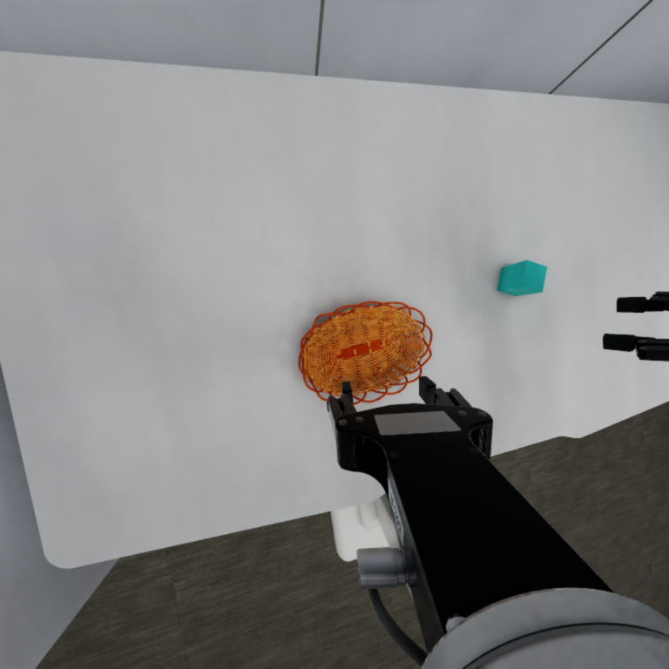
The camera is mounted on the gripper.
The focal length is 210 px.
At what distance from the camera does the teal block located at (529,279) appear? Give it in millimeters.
312

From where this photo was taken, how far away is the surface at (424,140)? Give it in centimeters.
31.7

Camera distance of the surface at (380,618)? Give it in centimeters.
6.5

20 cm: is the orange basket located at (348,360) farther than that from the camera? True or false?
True.

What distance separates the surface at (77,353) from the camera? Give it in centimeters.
24.4

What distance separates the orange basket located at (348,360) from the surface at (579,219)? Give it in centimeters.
49.0

